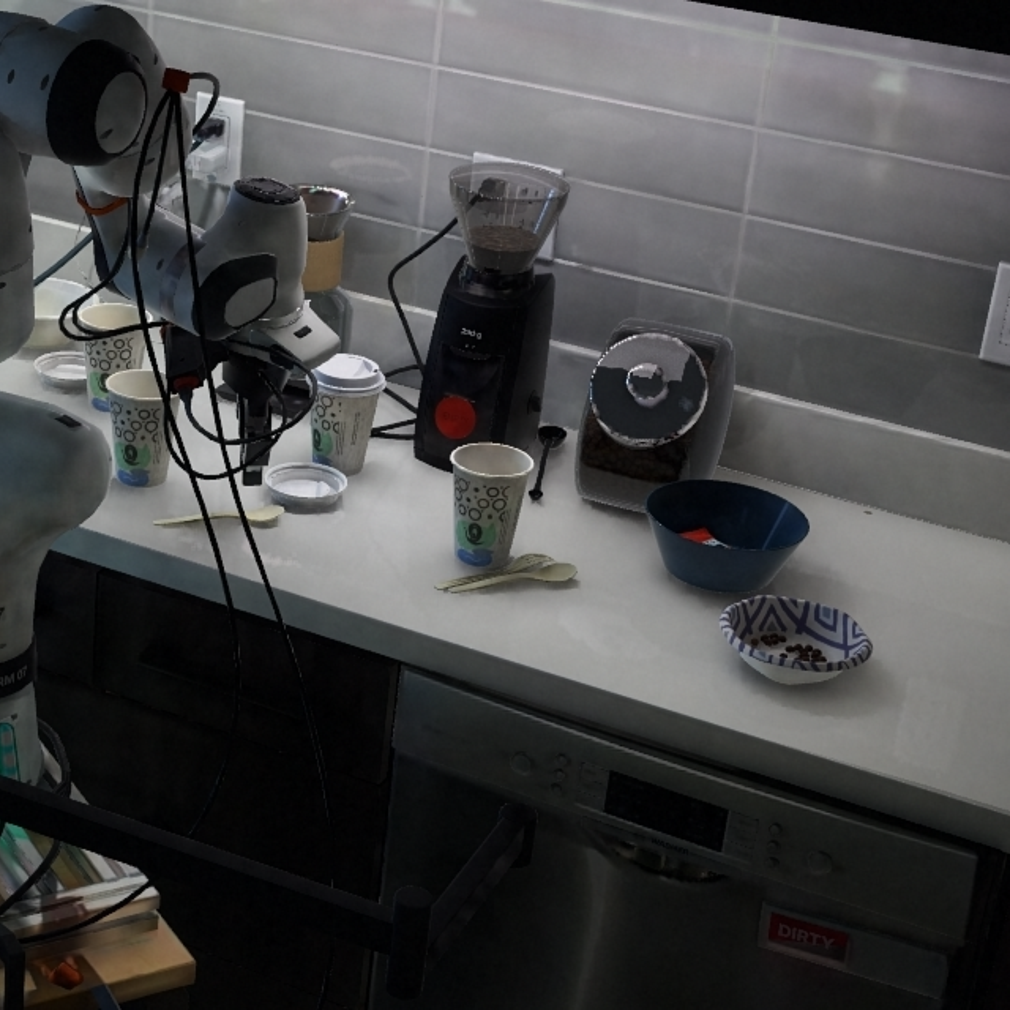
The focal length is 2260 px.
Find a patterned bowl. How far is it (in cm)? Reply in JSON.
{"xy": [775, 616], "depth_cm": 230.7}
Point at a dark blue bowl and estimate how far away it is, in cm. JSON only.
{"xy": [761, 559], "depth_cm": 235.0}
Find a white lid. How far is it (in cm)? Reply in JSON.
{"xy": [319, 485], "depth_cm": 256.3}
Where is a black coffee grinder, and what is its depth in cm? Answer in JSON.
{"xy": [501, 265], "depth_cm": 255.6}
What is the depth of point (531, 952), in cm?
233.0
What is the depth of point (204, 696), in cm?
244.4
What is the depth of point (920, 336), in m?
2.532
